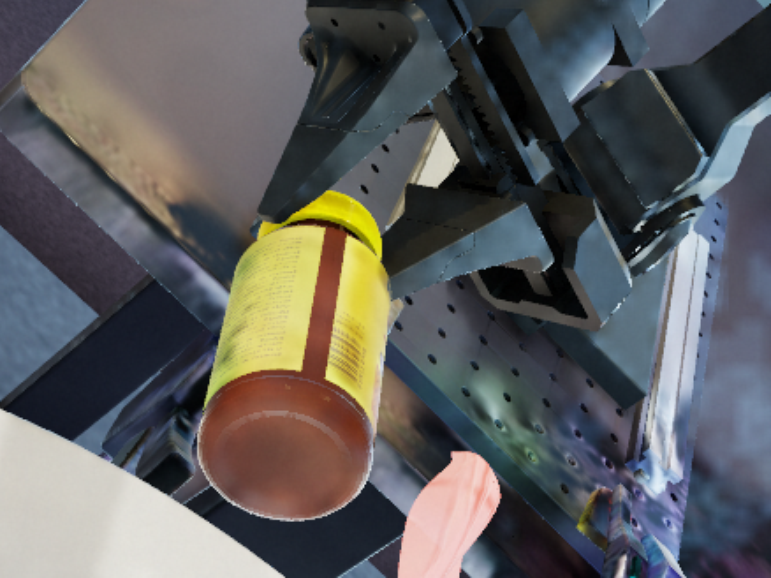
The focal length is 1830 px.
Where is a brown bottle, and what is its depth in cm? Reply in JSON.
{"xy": [330, 353], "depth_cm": 51.4}
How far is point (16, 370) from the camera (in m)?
2.39
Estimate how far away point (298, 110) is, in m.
1.02
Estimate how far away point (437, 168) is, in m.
1.04
